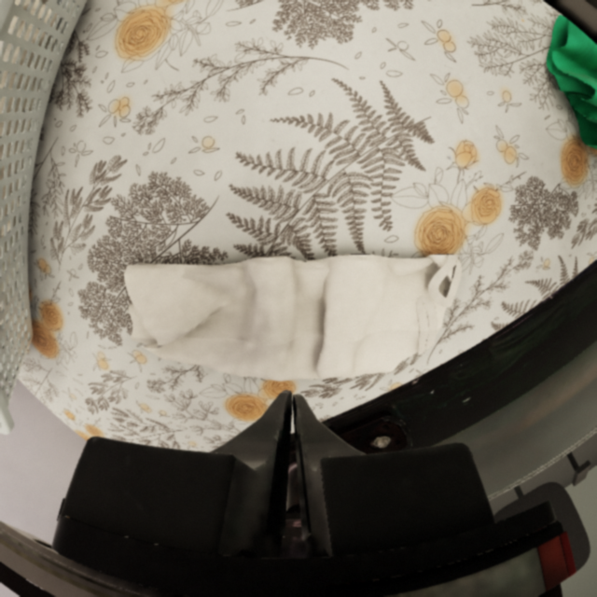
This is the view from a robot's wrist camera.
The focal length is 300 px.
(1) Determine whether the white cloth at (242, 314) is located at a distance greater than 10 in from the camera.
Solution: No
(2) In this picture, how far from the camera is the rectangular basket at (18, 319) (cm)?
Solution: 17.3
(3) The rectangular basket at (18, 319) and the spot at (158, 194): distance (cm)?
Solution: 16.6
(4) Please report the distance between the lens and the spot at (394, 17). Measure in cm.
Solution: 11.7
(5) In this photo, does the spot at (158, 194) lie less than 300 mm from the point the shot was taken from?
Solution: Yes
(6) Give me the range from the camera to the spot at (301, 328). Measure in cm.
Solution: 18.5
